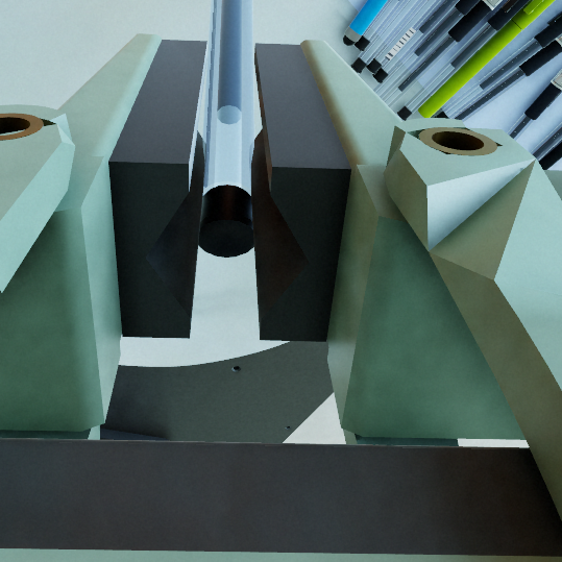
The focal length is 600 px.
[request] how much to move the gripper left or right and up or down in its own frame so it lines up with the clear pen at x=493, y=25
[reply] right 18.4 cm / down 5.4 cm
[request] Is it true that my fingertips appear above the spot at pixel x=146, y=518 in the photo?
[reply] yes
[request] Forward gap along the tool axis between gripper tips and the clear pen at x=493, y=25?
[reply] 33.3 cm
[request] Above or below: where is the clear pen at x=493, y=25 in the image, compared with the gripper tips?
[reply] above
